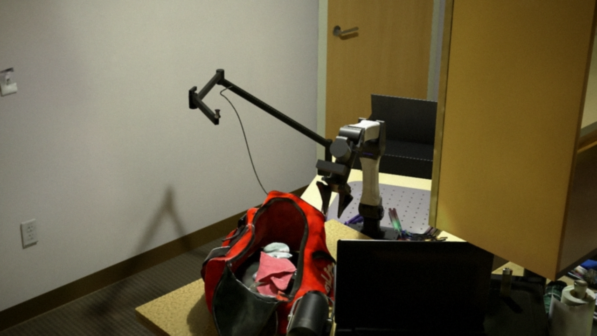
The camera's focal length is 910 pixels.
Report the depth value at the cabinet door at (447, 10). Tell me briefly.
Answer: The cabinet door at (447, 10) sits 1.79 metres from the camera.
Distance of the pink cloth at (279, 273) from camera < 6 metres?
Answer: yes
How much distance separates the camera from the laptop at (454, 278)? Answer in a sentence.
Answer: The camera's distance to the laptop at (454, 278) comes out to 2.08 metres.
How much further from the lens than the spot at pixel (581, 292) is the spot at pixel (408, 193)? Answer in a sentence.
Answer: The spot at pixel (408, 193) is more remote from the camera than the spot at pixel (581, 292) by 1.38 metres.
Given the spot at pixel (202, 63) and the spot at pixel (524, 226), return the one closer to the camera. Answer in a sentence.
Answer: Between the spot at pixel (202, 63) and the spot at pixel (524, 226), the one that comes first in depth is the spot at pixel (524, 226).
Say which is nearer to the lens: the spot at pixel (282, 256) or the spot at pixel (104, 79). Answer in a sentence.
Answer: Weighing the spot at pixel (282, 256) against the spot at pixel (104, 79) for camera distance, the nearer is the spot at pixel (282, 256).
What's the z-distance of the spot at pixel (65, 65) from the camera? Answer in a sentence.
Answer: The camera is separated from the spot at pixel (65, 65) by 3.90 metres.
How far would I have to move to get from the spot at pixel (65, 65) to the laptop at (454, 278) in a straight line? Answer in a sentence.
Answer: A straight line from the spot at pixel (65, 65) to the laptop at (454, 278) would be 2.37 metres long.
